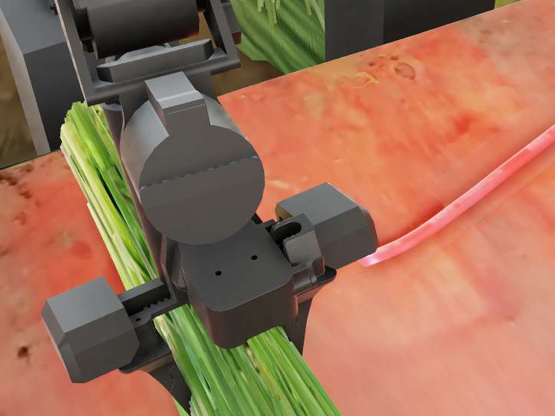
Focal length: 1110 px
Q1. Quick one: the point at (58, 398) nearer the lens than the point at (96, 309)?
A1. No.

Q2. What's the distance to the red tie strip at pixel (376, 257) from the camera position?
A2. 79.2 cm, roughly.

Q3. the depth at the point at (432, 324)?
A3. Around 77.0 cm.

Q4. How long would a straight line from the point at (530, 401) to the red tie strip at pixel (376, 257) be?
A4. approx 14.9 cm

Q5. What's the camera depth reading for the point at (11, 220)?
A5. Around 84.6 cm.

